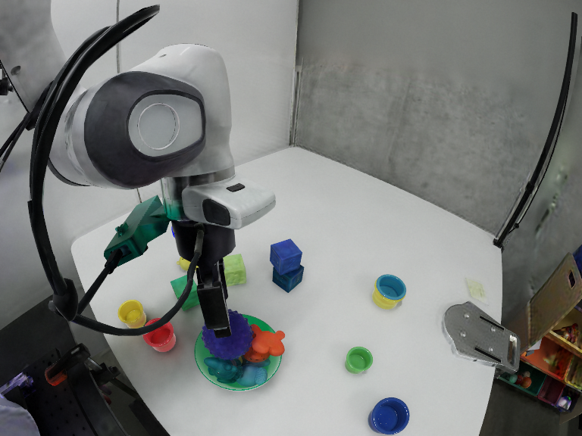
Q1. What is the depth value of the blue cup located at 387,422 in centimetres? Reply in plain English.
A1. It's about 33.4 cm away.

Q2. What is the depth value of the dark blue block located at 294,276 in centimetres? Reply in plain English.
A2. It's about 57.1 cm away.

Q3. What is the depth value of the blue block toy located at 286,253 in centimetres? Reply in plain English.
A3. It's about 55.3 cm away.

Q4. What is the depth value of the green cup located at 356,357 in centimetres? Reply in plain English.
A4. It's about 45.4 cm away.

